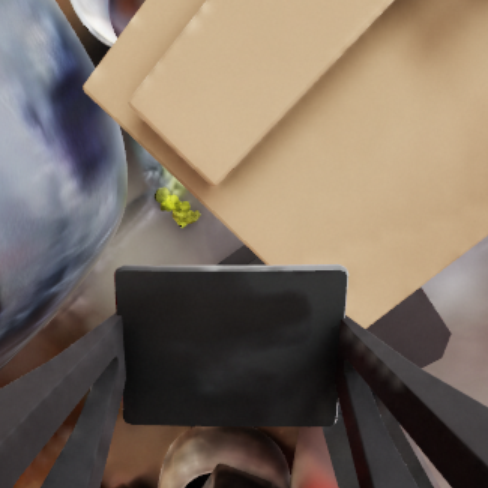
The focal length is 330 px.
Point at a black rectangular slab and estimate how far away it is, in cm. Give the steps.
Location: (209, 367)
Edge pixels: (123, 345), (337, 345)
Apparent size = 337 - 123 = 214 px
Actual size ≈ 6.8 cm
Depth = focal length · actual size / apparent size = 330 · 6.8 / 214 = 10.5 cm
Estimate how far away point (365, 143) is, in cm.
24.0
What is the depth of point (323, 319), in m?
0.102
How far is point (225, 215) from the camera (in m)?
0.262
